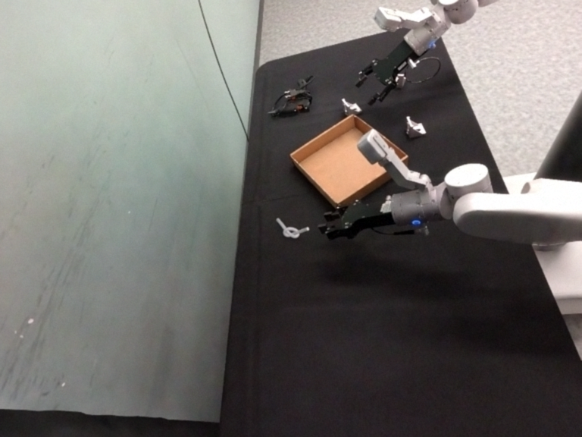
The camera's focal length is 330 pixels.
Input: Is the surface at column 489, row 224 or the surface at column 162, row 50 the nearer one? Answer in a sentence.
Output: The surface at column 489, row 224 is the nearer one.
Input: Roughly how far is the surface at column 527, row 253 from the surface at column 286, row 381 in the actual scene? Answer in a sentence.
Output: The distance is about 0.508 m.
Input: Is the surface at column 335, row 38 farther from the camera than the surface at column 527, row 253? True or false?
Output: true
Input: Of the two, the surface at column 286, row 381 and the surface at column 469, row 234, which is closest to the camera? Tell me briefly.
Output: The surface at column 469, row 234, I think.
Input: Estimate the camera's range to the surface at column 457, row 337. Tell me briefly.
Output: Around 0.577 m.
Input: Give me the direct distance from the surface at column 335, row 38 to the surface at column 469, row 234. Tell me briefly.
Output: Just about 2.409 m.
